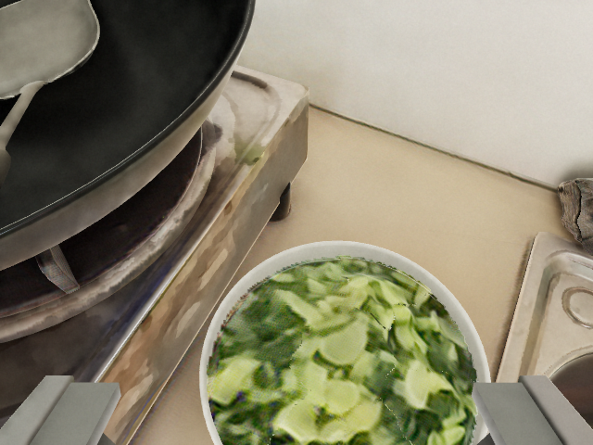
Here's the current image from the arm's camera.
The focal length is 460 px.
camera to the chopped greens near (358, 346) longer than camera to point (220, 209)? Answer yes or no. No
How far away does point (56, 95) sit from the point where this was shot? 300 millimeters
I need to know: is point (321, 183) over 200 millimeters from the camera? Answer yes or no. Yes
Need depth of point (99, 334) from the camera. 231 millimeters
What depth would a depth sensor at the camera report for point (184, 184)? 277 millimeters
Which has the lower depth value, point (6, 94) or point (305, 183)? Point (6, 94)
